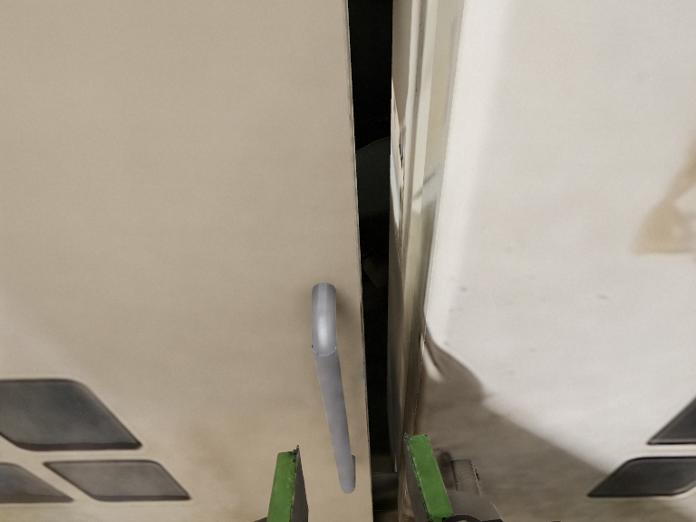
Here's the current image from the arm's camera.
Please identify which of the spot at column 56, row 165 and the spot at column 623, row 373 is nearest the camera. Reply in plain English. Comparing the spot at column 56, row 165 and the spot at column 623, row 373, the smaller distance from the camera belongs to the spot at column 56, row 165.
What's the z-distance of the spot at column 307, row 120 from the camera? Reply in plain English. Measured from the camera, the spot at column 307, row 120 is 5.2 inches away.
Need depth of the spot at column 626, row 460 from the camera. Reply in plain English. The spot at column 626, row 460 is at a depth of 13.3 inches.
